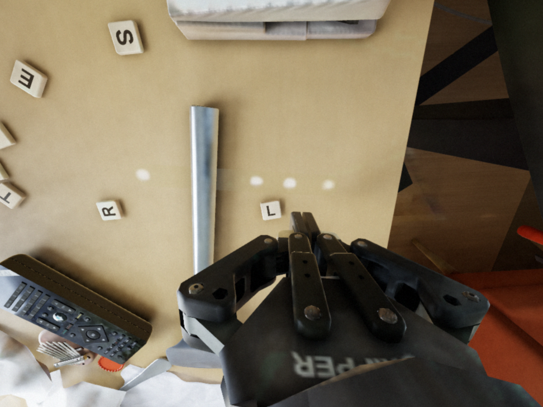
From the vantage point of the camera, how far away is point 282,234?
138 millimetres

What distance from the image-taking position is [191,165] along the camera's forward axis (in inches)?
6.82

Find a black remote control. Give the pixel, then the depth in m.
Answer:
[23, 275], 0.199 m

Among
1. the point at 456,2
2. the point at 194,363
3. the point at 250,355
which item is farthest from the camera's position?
the point at 456,2

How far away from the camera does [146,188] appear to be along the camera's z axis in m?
0.199

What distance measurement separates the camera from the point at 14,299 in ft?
0.677

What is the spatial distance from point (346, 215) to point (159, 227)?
19.2 cm

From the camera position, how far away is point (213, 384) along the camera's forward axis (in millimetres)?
310

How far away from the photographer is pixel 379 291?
82 mm

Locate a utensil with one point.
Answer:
[152, 369]

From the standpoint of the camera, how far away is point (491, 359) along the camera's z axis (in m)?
0.716

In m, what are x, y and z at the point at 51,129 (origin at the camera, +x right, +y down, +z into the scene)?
(-0.185, -0.062, 0.176)

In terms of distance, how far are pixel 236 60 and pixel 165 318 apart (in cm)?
29.1

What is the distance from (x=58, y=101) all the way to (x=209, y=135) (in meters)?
0.127

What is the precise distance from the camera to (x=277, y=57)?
16.5cm

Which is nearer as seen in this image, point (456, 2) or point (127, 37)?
point (127, 37)

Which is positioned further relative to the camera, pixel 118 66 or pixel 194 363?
pixel 194 363

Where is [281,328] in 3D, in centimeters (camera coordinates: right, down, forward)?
(0.3, 4.2, 7.2)

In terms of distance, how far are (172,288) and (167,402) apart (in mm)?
222
